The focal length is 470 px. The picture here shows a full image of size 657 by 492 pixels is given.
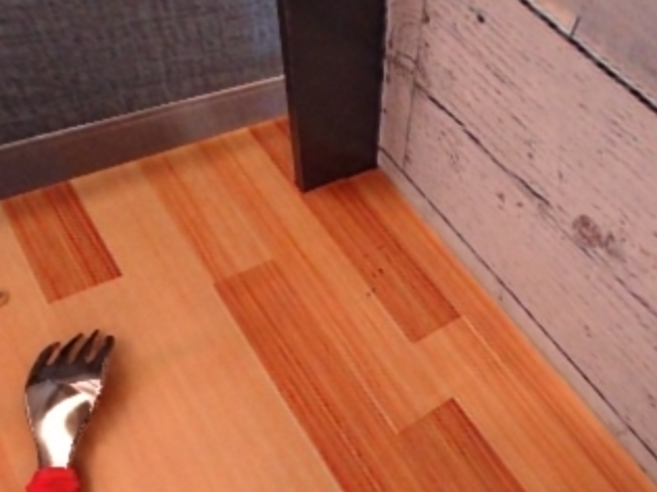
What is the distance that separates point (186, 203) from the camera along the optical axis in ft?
0.886

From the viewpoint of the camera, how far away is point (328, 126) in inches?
9.82

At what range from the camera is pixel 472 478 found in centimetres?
17.0

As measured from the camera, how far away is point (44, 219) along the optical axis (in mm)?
265

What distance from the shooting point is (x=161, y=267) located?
24.4 centimetres

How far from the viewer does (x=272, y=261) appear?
0.245m

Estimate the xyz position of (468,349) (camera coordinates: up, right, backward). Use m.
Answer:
(-0.049, 0.067, -0.208)

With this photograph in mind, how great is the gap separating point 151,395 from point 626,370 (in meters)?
0.190

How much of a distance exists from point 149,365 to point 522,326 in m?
0.166

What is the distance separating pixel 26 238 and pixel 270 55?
0.625ft

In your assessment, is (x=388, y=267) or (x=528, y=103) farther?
(x=388, y=267)

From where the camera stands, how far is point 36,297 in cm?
23.7

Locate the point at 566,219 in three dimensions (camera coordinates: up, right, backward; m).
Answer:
(0.009, 0.088, -0.164)

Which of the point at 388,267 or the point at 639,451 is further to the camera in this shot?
the point at 388,267

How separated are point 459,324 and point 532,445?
0.066 meters

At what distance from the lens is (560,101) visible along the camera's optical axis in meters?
0.151

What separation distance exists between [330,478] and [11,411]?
4.84 inches

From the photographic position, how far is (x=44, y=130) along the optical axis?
0.331m

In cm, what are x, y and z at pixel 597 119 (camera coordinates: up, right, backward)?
(3.8, 8.3, -13.9)
